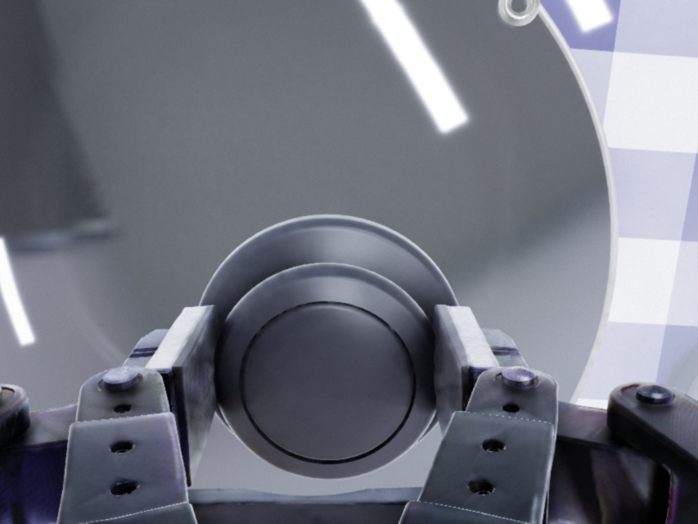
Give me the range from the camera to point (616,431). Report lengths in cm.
10.9 centimeters.
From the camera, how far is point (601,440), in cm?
11.0 centimeters.
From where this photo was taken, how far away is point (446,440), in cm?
8.9 centimeters.
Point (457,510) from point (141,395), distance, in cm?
5.7 centimeters.
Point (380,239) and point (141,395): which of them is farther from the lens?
Point (380,239).
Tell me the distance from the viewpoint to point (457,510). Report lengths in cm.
7.1 centimeters.
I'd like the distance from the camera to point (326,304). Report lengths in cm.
14.8 centimeters.
